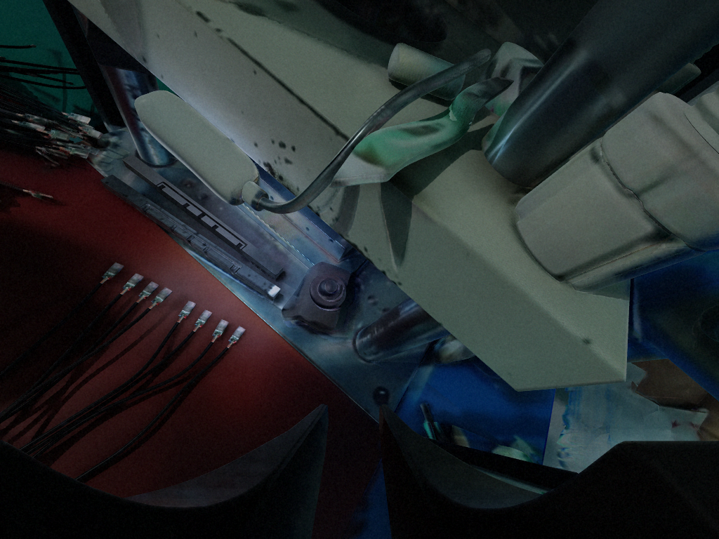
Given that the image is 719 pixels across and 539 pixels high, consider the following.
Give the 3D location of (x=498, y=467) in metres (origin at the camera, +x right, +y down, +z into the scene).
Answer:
(0.091, 0.130, 0.171)

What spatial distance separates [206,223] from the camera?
0.299 m

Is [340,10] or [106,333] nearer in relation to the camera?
[340,10]

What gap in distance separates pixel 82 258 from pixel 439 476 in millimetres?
360

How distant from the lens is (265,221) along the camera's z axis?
0.331 metres

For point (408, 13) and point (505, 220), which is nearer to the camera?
point (505, 220)

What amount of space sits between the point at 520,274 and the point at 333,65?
0.420ft

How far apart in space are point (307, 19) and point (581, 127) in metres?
0.142

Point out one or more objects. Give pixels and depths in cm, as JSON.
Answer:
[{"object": "grey slotted metal bar", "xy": [139, 199], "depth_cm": 28.1}, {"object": "white lamp", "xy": [175, 133], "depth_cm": 13.6}, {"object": "black cable", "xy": [167, 291], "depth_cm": 25.8}]

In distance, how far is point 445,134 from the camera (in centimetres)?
11.5

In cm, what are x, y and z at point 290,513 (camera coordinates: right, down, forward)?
(-1.6, 5.6, 5.9)

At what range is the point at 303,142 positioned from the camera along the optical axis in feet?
0.387

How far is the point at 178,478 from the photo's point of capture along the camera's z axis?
0.700 feet

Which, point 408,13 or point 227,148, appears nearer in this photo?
point 227,148

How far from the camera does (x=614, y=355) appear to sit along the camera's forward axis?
0.102m

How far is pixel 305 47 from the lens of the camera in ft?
0.408

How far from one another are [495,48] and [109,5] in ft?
0.854

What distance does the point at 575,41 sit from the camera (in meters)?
0.097
